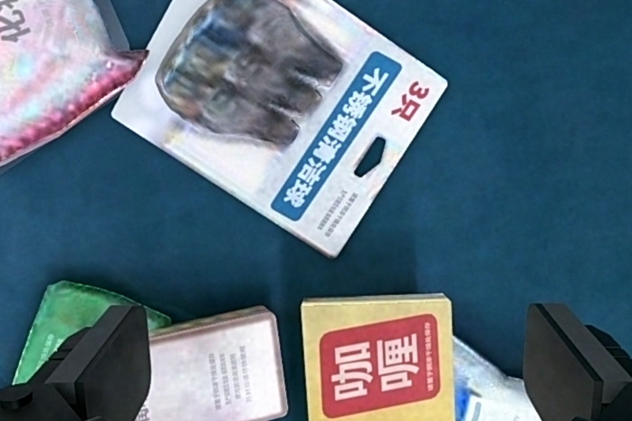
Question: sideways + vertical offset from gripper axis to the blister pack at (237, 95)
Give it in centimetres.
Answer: left by 5.5 centimeters and up by 3.8 centimeters

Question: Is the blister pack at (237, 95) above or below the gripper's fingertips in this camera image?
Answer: above

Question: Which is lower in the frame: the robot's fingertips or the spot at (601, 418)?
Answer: the spot at (601, 418)

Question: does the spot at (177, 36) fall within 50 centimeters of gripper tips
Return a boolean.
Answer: true

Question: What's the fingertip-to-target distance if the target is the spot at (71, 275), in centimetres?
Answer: around 28.6 centimeters

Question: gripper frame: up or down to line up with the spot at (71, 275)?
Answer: down

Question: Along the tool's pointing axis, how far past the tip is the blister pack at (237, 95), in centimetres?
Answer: around 23.0 centimeters

